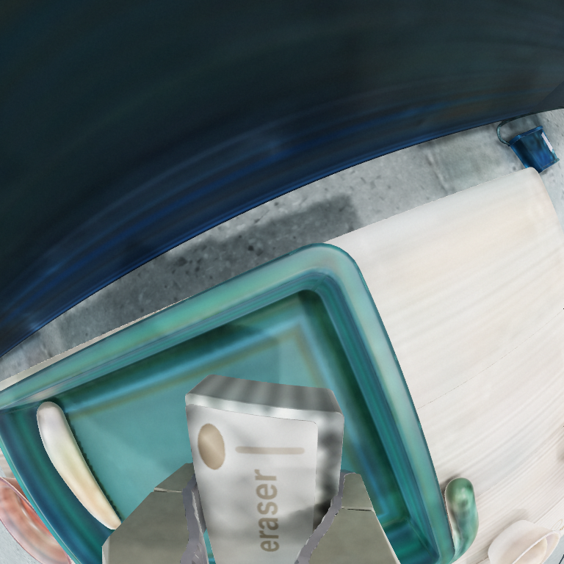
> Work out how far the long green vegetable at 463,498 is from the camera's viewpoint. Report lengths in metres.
Approximately 0.160 m.
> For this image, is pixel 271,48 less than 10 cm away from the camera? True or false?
False.
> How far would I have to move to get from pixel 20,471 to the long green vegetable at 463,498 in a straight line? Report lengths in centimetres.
Approximately 38.8 cm.
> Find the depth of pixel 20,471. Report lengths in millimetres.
Approximately 135 mm.
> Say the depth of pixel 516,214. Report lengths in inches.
Approximately 8.0 in.
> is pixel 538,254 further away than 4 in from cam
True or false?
True.
